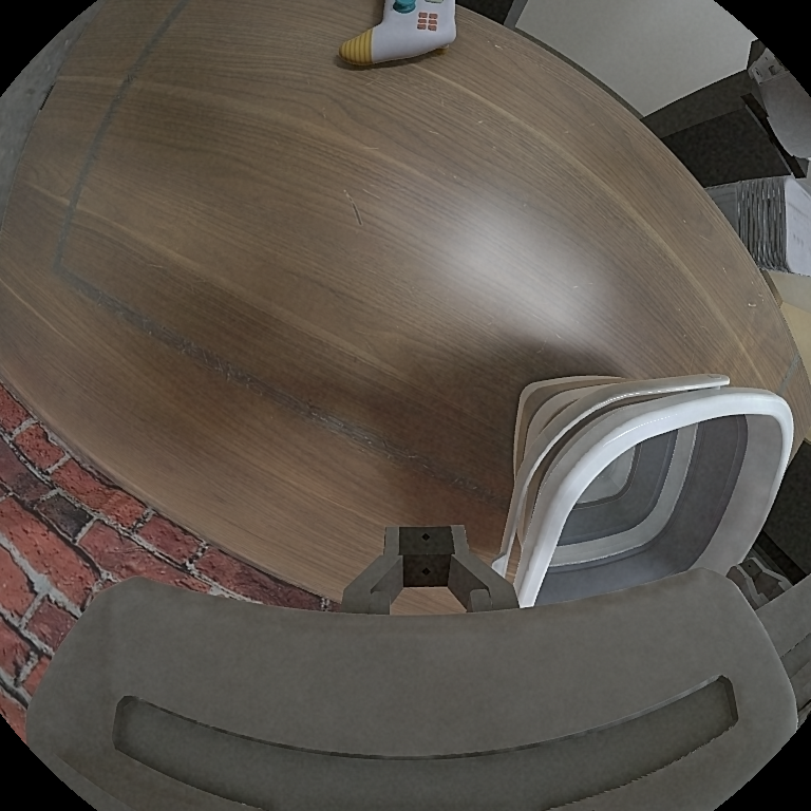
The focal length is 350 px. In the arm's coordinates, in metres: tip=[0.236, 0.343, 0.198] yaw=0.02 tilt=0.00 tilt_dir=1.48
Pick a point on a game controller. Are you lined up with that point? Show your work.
Game controller: at (406, 33)
Going straight down, the gripper lands at: (412, 374)
Gap right in the image ≈ -0.006 m
Gap up in the image ≈ 0.326 m
Image right, in the arm's axes = (cos(yaw), sin(yaw)) = (cos(0.02), sin(0.02)) = (1.000, 0.020)
Image up, in the arm's axes = (-sin(yaw), cos(yaw)) = (-0.020, 1.000)
Move = gap right × image right + gap up × image up = -0.006 × (1.000, 0.020) + 0.326 × (-0.020, 1.000) = (-0.013, 0.326) m
New position = tip + move = (0.236, 0.343) + (-0.013, 0.326) = (0.223, 0.669) m
Length of the move = √((-0.013)² + 0.326²) = 0.326 m
Lined up (within 0.02 m)? 0.326 ≥ 0.02, so no
